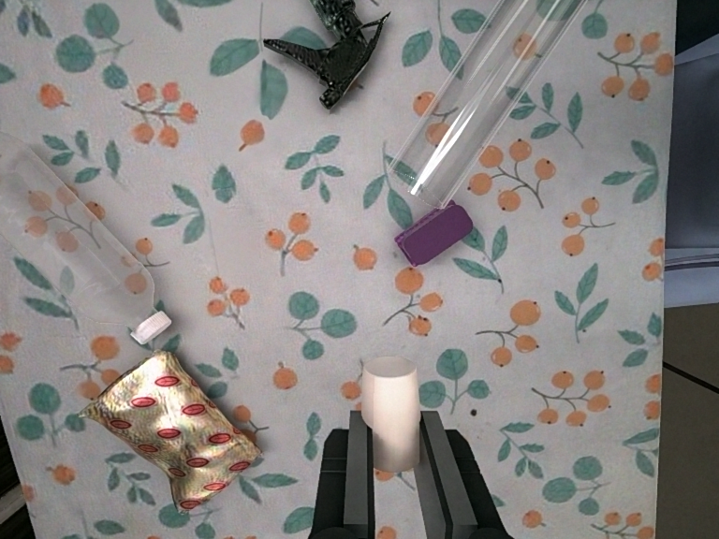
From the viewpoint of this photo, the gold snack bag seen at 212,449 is 32.5 centimetres away.
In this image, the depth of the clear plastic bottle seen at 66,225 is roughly 27.9 centimetres.
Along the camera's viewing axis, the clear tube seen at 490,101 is 8.3 centimetres out.
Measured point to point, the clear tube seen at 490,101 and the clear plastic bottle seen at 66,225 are 33.9 centimetres apart.
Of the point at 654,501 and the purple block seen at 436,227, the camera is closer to the purple block seen at 436,227.
